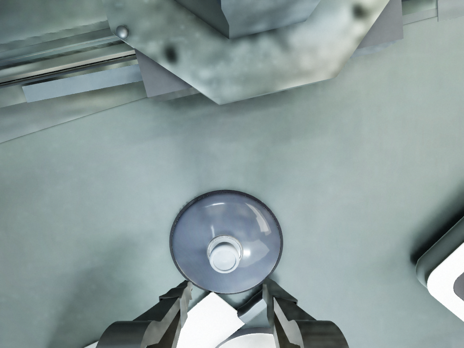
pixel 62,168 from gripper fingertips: 19.2 centimeters.
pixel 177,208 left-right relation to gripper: Left.
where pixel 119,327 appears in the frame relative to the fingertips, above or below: Below.
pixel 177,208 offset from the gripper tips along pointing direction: 5.6 centimeters.
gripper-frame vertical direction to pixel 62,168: Up.
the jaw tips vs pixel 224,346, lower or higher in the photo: Higher.
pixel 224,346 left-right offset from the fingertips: Left by 0.5 centimeters.
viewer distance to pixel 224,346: 24.0 centimeters.
